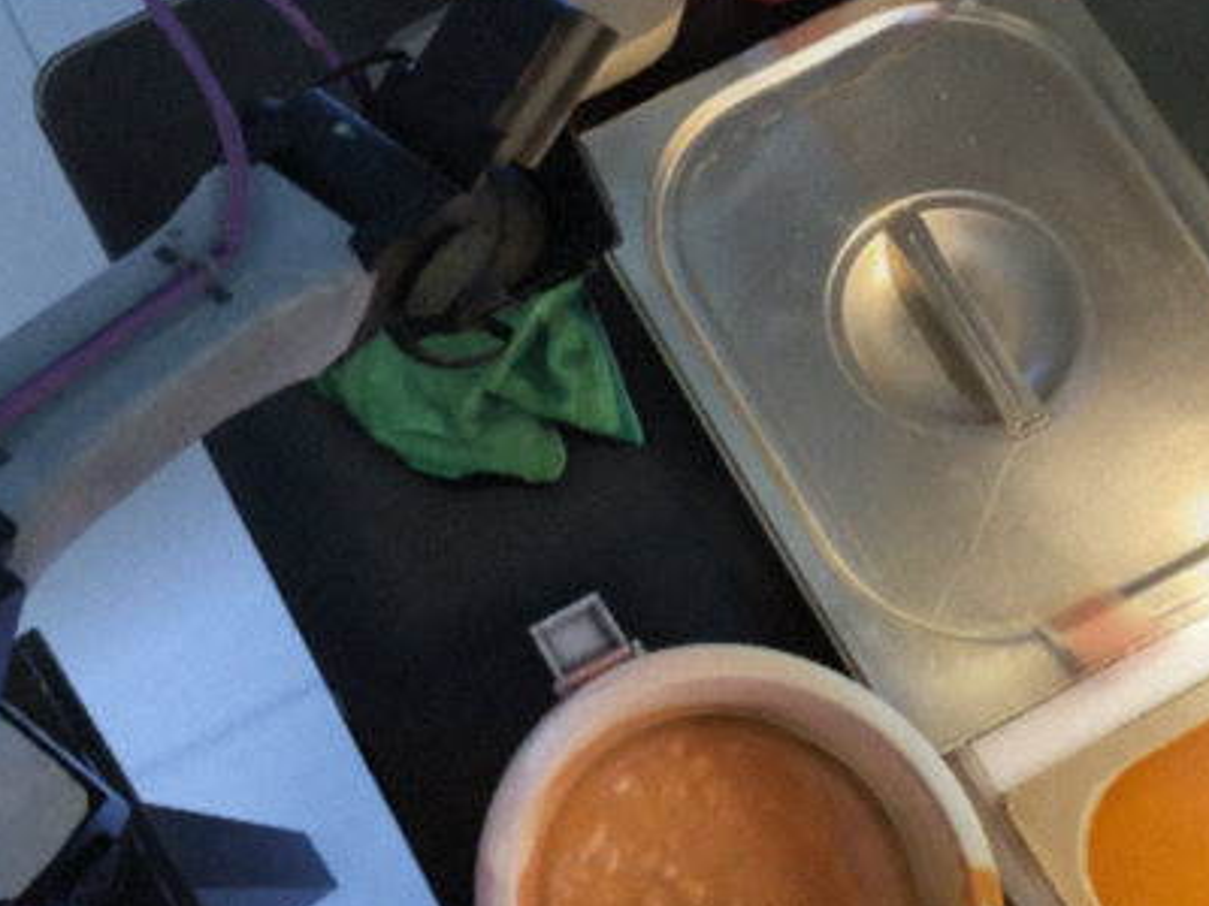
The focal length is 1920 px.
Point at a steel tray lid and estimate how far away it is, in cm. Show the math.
Location: (962, 285)
Edges: (801, 21), (1162, 634)
Size in pixels = √((1162 - 801)² + (634 - 21)²) = 711 px
Actual size ≈ 34.0 cm
Depth = focal length × actual size / size in pixels = 1920 × 34.0 / 711 = 91.8 cm
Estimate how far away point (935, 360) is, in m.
0.931
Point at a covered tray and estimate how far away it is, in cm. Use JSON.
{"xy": [835, 73], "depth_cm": 95.8}
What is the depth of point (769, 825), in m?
0.864
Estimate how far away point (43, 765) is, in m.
0.717
